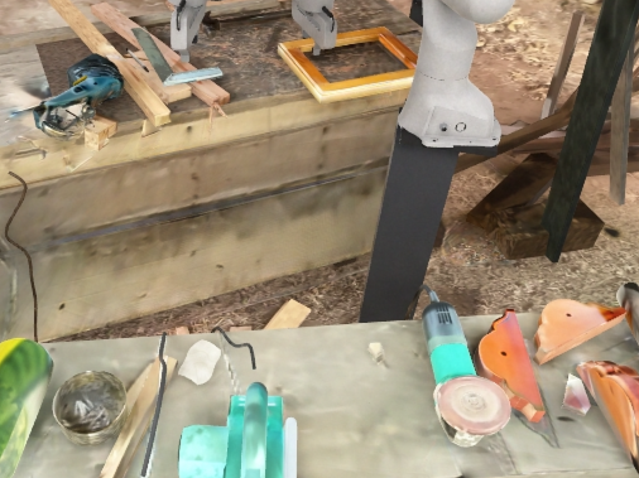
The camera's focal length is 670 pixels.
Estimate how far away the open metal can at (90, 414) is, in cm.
97.9
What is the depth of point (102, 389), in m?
1.020
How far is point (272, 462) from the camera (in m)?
0.866
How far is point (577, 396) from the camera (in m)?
1.037
